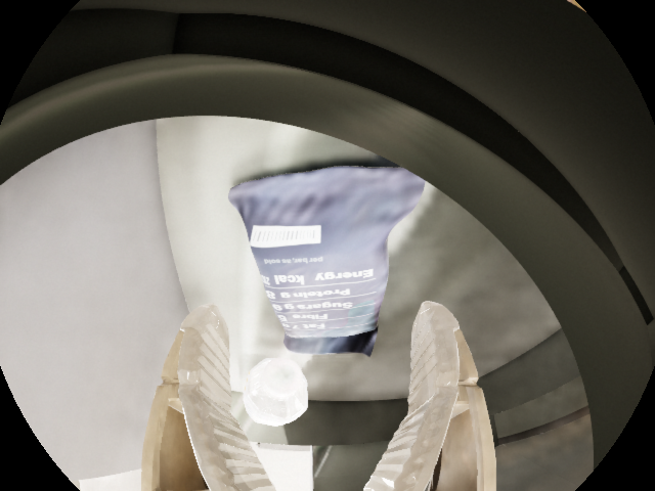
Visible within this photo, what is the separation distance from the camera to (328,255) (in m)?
0.09

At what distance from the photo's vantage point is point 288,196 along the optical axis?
8.1cm

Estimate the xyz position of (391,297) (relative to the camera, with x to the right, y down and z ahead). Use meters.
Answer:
(0.039, 0.032, 0.141)

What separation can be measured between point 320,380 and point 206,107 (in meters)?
0.33

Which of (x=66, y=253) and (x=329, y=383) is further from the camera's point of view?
(x=329, y=383)

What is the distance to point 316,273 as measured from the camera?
0.10 metres

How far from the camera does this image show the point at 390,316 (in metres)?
0.16

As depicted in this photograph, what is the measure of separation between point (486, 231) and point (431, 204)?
41mm

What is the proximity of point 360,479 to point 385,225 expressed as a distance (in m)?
0.55

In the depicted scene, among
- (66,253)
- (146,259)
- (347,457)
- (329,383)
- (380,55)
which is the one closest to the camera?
(66,253)

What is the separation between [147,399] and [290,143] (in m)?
0.14

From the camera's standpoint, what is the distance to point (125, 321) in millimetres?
68

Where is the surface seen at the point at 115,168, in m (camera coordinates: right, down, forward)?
(-0.064, -0.023, 0.050)

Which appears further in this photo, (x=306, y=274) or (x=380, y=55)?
(x=306, y=274)

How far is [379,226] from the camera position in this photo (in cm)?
8.5

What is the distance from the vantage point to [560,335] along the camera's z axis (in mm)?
258

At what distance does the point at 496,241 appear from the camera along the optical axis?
4.31 inches

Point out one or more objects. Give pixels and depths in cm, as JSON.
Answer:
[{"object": "dark blue snack bar packet", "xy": [308, 276], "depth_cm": 9.7}]
